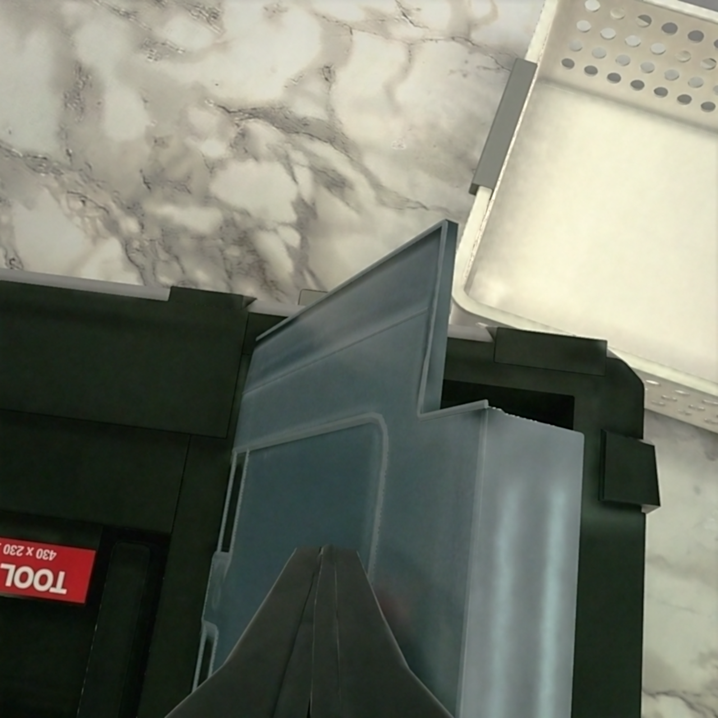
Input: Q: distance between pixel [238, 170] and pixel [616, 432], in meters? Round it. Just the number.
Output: 0.32
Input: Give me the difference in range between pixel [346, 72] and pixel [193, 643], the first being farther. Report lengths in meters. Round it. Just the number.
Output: 0.29
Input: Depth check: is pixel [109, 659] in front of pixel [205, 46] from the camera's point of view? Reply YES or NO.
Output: YES
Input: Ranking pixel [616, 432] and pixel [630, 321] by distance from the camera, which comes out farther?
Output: pixel [630, 321]
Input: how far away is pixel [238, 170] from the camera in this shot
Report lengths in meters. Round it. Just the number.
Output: 0.47
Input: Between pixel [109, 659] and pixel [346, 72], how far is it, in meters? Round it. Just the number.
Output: 0.40
